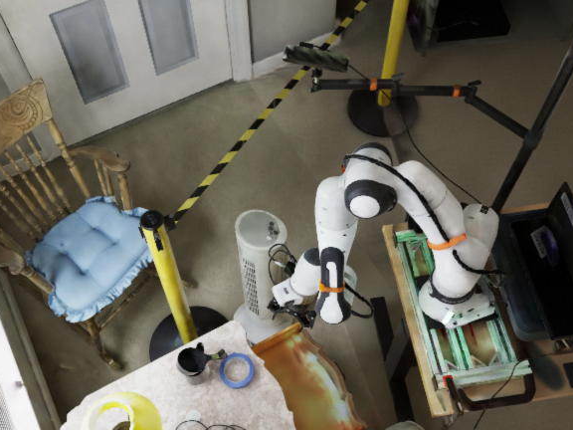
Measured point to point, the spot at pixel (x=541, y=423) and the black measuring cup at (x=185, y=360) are 1.43 m apart.
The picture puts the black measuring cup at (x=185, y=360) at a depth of 2.01 m.
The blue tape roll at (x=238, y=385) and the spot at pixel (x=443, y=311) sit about 0.66 m from each other.
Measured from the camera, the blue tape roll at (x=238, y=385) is 2.04 m away.
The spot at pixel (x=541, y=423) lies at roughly 2.53 m from the camera.
